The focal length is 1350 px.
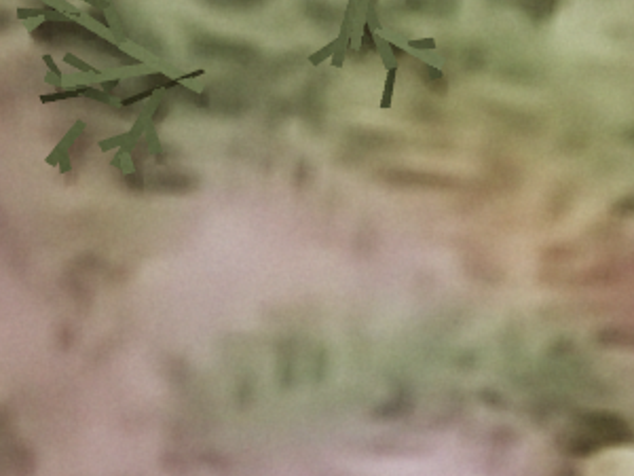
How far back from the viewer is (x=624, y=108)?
22.2cm

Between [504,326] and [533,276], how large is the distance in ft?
0.04

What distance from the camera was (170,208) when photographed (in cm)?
23.5

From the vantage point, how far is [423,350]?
0.812 ft

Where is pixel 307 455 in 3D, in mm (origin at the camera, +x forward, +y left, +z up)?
(261, 2, -41)

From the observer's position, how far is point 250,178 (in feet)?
0.76

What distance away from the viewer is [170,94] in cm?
22.4

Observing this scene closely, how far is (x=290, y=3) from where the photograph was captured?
0.21m

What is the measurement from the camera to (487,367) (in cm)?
24.9

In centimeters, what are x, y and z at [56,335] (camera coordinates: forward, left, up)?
(24.9, 4.7, -1.8)

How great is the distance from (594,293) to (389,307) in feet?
0.12

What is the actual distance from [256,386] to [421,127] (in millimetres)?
61

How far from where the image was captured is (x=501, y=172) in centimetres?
22.9

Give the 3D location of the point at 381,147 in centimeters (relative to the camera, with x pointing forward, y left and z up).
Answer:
(22.7, -1.1, 1.5)

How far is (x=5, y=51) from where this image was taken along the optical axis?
22.1 centimetres

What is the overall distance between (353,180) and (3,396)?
0.262 ft
